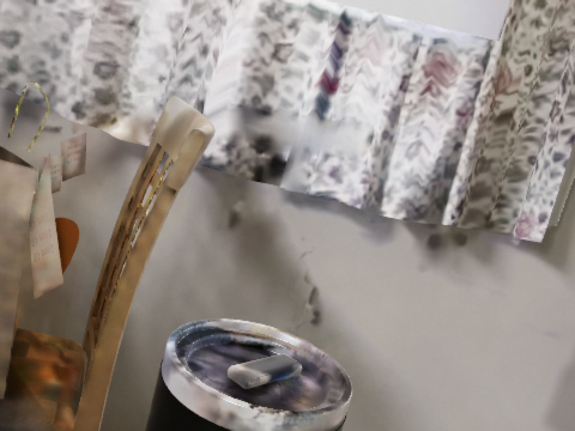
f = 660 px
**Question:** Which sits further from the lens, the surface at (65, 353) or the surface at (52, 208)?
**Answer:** The surface at (65, 353)

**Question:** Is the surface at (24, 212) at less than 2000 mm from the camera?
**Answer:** Yes

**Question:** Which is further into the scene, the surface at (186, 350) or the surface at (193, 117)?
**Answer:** The surface at (193, 117)

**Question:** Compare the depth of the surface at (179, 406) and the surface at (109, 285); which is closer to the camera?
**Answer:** The surface at (179, 406)

